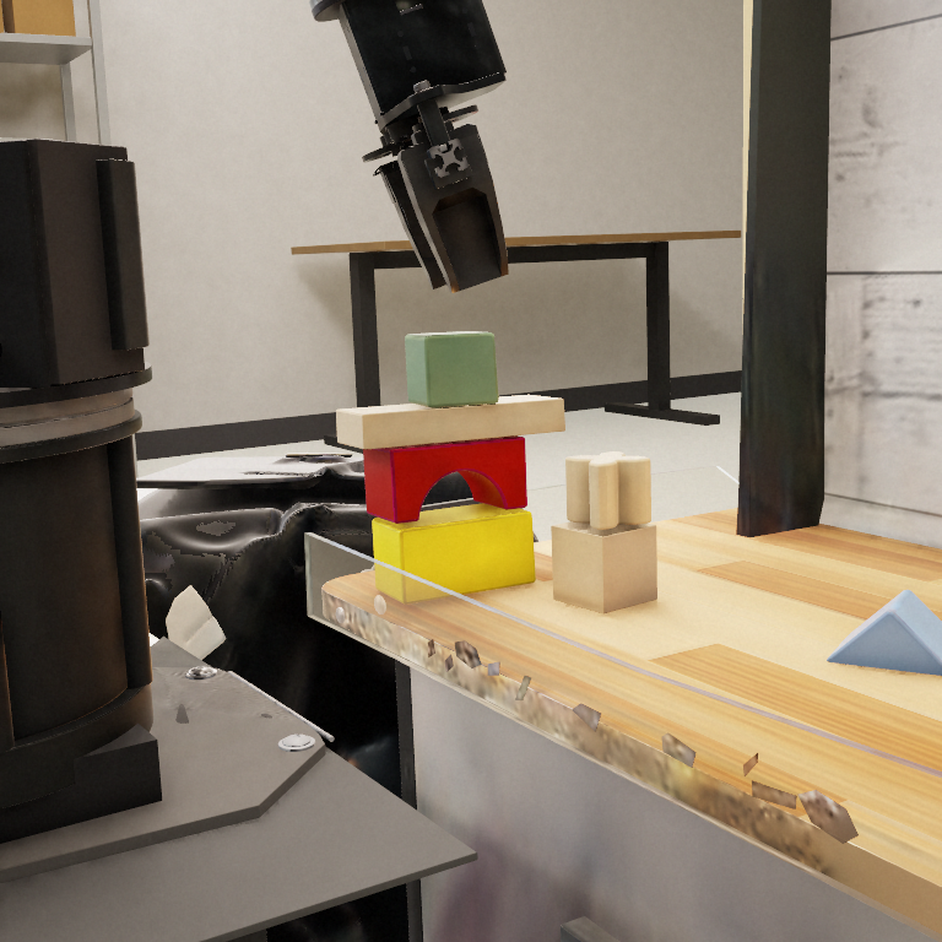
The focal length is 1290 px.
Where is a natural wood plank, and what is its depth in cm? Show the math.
Position in the image: (516, 420)
Opposite edges: (337, 430), (564, 413)
Size in the image = √((564 − 337)² + (430 − 413)²) = 228 px
True size ≈ 9.3 cm
Distance = focal length × true size / size in the image = 1290 × 9.3 / 228 = 52.6 cm
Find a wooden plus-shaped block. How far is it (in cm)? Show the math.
Position in the image: (604, 488)
Opposite edges: (566, 490), (651, 490)
Size in the image = 651 − 566 = 85 px
True size ≈ 3.2 cm
Distance = focal length × true size / size in the image = 1290 × 3.2 / 85 = 48.6 cm
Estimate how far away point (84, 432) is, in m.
0.26
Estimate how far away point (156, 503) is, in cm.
87.3
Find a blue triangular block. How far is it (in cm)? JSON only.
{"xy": [903, 638], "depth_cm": 40.4}
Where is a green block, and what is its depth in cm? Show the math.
Position in the image: (467, 372)
Opposite edges: (449, 332), (453, 405)
Size in the image = √((453 − 449)² + (405 − 332)²) = 73 px
True size ≈ 2.9 cm
Distance = focal length × true size / size in the image = 1290 × 2.9 / 73 = 51.2 cm
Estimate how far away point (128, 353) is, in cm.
26.9
